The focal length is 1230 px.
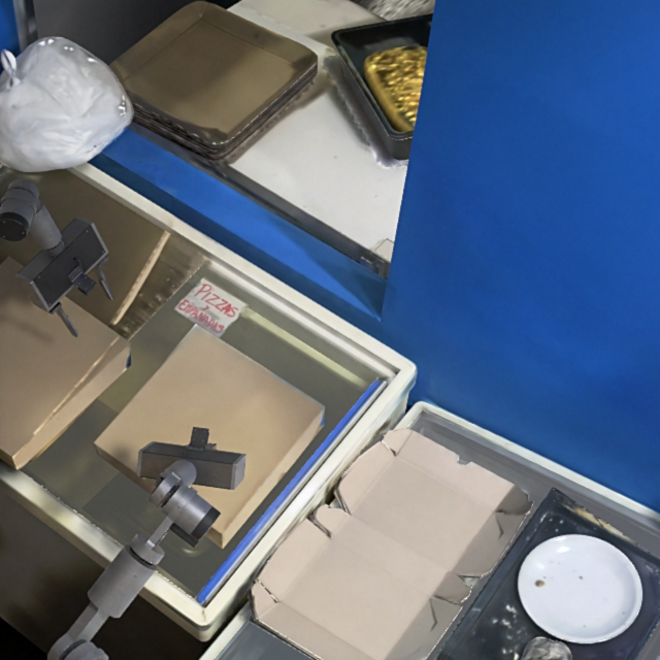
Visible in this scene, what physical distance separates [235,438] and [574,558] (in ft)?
2.157

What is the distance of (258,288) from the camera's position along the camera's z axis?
2551 millimetres

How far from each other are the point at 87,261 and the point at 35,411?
312 millimetres

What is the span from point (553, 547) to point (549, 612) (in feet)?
0.414

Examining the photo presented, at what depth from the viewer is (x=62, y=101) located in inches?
101.82

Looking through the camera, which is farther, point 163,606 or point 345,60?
point 345,60

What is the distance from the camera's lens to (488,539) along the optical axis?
2.241 m

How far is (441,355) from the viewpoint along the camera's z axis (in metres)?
2.381

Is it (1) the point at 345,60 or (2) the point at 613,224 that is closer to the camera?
(2) the point at 613,224

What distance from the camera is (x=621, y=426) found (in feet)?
7.172

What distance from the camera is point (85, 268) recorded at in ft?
7.277

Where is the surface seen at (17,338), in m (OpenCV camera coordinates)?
(-0.608, 0.017, 2.394)

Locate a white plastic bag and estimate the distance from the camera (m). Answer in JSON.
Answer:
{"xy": [53, 75], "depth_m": 2.613}

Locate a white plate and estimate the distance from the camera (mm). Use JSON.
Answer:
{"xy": [569, 578], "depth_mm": 2181}

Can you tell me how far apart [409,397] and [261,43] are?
963 millimetres

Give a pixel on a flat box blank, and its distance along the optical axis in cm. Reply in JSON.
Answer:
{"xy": [366, 611], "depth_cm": 215.8}

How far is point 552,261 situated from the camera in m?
2.041

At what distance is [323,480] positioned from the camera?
2.289 metres

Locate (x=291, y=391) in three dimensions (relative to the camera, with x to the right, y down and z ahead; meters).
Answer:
(-0.074, 0.118, 2.361)
